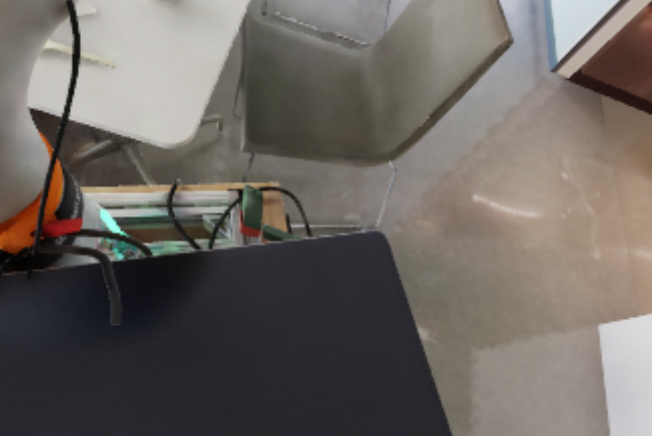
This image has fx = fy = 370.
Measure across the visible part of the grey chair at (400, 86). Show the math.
Real size ≈ 66.9 cm
Endpoints: (241, 148), (513, 43)
Apparent size = √((513 − 241)² + (148 − 43)²) = 292 px
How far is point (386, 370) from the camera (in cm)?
34.3
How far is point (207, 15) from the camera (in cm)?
71.8
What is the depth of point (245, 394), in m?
0.308
